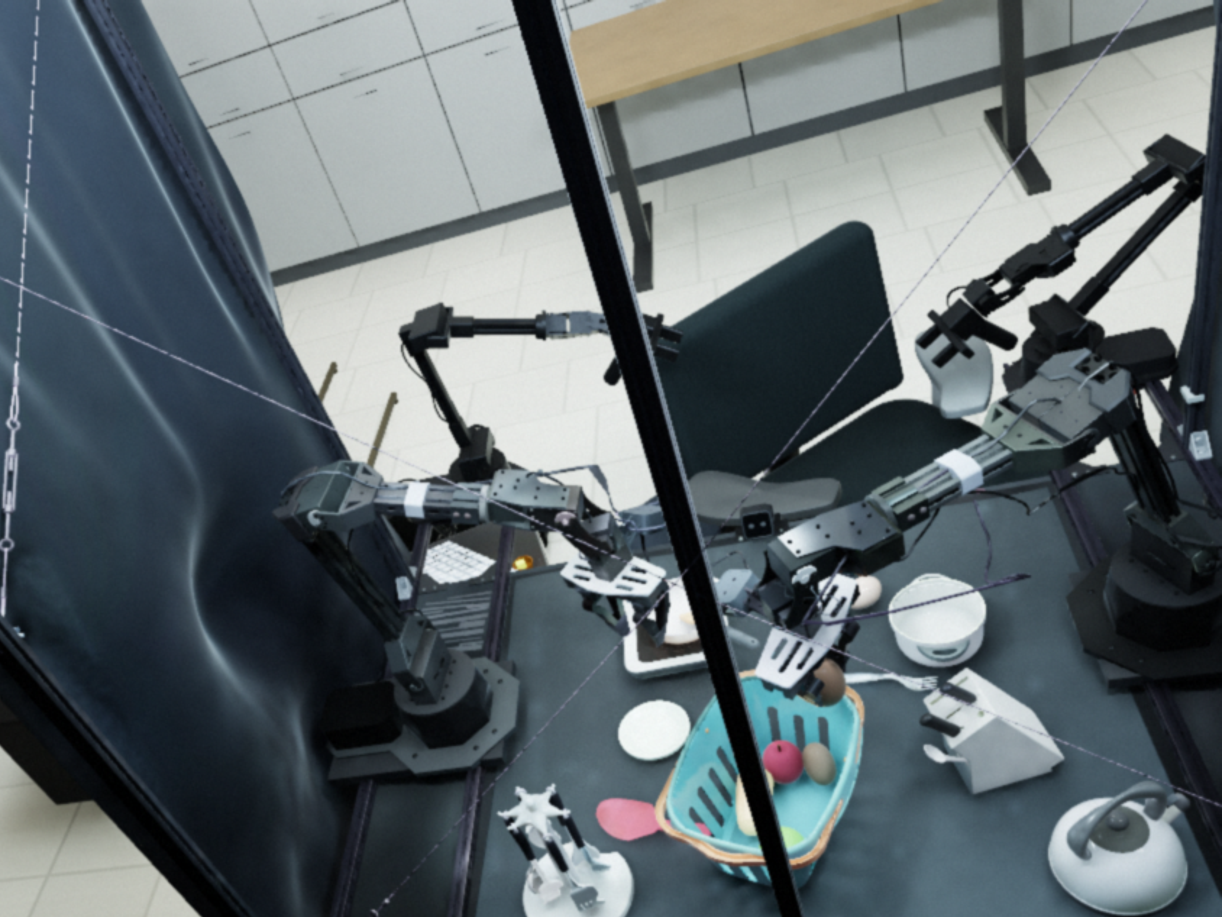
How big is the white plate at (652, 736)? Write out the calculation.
Real span ~ 9.8 cm
Edges: (622, 746), (686, 714)
Span in pixels = sqrt((686 - 622)**2 + (746 - 714)**2) = 72 px
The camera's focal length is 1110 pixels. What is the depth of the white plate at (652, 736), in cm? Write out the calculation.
Depth = focal length * real span / span in pixels = 1110 * 9.8 / 72 = 151.1 cm
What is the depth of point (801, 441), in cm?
217.9
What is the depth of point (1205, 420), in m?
1.543
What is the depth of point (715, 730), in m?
1.370
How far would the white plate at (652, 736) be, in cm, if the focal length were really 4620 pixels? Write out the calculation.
Depth = focal length * real span / span in pixels = 4620 * 9.8 / 72 = 628.8 cm
